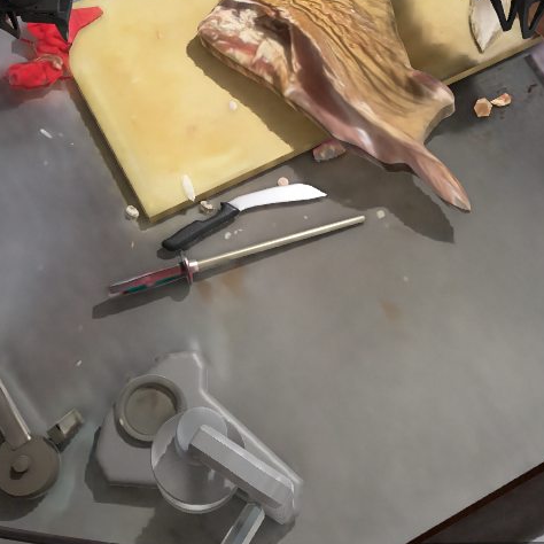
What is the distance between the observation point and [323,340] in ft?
3.37

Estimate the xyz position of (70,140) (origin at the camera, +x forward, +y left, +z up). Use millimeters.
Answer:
(1132, 339, 221)

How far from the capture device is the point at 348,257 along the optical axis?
1078 millimetres

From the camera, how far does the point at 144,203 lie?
3.511ft

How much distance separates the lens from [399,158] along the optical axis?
1.06 meters

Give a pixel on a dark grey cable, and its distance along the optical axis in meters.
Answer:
(84, 543), 0.837 meters

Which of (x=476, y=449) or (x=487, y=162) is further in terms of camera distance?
(x=487, y=162)

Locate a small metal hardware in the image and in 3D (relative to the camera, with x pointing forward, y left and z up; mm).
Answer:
(25, 478), at (904, 332, -278)

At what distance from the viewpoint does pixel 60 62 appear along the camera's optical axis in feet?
3.76

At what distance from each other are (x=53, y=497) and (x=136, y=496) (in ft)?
0.37

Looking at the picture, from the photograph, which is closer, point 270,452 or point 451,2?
point 270,452

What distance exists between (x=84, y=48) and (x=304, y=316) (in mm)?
606

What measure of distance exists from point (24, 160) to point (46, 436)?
0.46 m

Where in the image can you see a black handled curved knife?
(189,230)

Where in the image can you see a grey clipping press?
[220,468]

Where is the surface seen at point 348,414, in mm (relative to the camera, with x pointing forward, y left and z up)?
(989, -112, -210)

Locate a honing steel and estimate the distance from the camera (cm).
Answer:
(141, 285), 100.8 cm

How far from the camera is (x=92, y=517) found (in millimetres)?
923

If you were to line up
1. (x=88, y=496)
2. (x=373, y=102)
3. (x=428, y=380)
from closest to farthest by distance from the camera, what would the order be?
(x=88, y=496) < (x=428, y=380) < (x=373, y=102)

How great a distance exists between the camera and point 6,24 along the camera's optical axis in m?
1.06

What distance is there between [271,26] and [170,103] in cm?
21.0

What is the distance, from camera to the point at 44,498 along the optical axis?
92.9 centimetres
